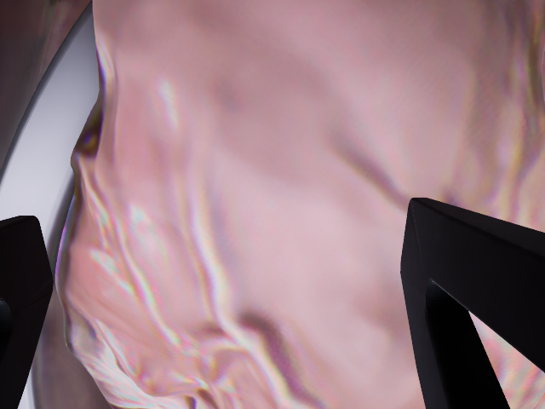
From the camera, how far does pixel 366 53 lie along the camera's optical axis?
107 millimetres

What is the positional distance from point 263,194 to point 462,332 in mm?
54

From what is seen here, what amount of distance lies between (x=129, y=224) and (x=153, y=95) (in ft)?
0.105

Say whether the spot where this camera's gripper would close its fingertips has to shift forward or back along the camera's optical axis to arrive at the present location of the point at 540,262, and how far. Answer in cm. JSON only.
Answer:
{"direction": "back", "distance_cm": 4.4}

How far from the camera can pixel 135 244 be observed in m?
0.129

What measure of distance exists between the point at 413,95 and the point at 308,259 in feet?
0.139

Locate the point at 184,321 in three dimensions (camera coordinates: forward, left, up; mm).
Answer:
(139, 22, -29)

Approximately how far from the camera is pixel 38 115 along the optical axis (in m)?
0.131

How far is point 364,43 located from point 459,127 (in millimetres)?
27

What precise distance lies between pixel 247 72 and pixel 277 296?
5.3 centimetres

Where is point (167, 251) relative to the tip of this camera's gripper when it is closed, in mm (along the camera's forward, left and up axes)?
(37, 16, -5)

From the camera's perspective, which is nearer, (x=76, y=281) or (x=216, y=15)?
(x=216, y=15)

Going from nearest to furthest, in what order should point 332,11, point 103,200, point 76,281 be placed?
point 332,11, point 103,200, point 76,281

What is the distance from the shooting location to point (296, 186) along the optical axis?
11.7 cm

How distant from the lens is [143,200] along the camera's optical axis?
0.122m

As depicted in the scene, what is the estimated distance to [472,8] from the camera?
10.5 cm

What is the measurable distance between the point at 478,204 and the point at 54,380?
0.139 metres

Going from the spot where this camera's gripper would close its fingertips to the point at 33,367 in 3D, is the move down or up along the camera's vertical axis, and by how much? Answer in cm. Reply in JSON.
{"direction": "down", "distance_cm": 4.2}

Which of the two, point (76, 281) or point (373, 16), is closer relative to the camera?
point (373, 16)

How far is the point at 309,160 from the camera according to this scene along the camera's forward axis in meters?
0.115

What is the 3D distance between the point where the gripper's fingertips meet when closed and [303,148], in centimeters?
3.3

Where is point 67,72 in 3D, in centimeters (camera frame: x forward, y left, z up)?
(12.7, 4.7, 3.0)

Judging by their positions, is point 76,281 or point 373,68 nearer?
point 373,68

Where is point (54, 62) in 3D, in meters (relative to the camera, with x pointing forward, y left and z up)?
(0.127, 0.050, 0.032)

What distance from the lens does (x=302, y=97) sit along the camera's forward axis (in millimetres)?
111

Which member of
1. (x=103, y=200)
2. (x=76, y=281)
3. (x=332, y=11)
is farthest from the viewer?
(x=76, y=281)

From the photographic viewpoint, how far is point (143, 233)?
127mm
